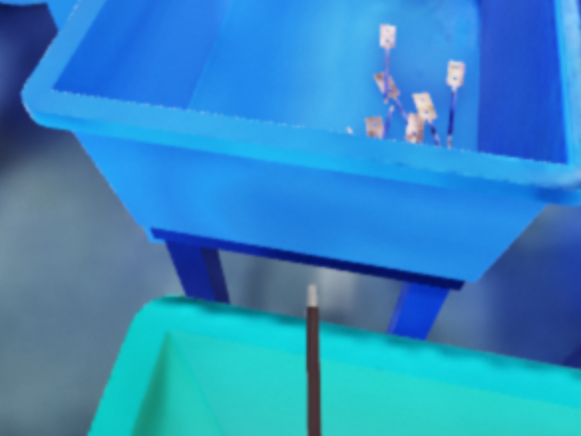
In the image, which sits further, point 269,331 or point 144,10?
point 144,10

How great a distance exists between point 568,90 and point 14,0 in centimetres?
120.0

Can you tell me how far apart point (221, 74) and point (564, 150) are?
1.048 ft

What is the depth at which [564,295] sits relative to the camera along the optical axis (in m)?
0.812

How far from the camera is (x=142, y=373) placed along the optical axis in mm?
211

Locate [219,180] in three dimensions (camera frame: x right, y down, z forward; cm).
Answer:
(-4.3, -2.3, 34.4)

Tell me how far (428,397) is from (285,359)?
0.059m

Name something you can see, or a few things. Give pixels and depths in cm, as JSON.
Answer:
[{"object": "blue bin", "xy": [199, 94], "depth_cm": 50.1}, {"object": "dark wire", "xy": [311, 307], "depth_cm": 15.8}, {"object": "wires", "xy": [412, 130], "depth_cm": 46.6}]

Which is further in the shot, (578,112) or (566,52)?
(566,52)

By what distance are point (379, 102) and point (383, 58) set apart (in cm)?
5.7

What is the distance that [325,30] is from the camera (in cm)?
54.6

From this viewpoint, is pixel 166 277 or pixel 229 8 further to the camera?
pixel 166 277

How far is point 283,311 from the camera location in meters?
0.804

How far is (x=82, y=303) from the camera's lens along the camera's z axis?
0.815 metres

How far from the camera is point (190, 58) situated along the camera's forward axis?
48.2 centimetres

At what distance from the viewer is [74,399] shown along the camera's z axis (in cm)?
74.1

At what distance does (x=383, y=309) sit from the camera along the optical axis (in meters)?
0.804

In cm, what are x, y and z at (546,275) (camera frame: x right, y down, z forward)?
(37.8, 8.5, 83.0)
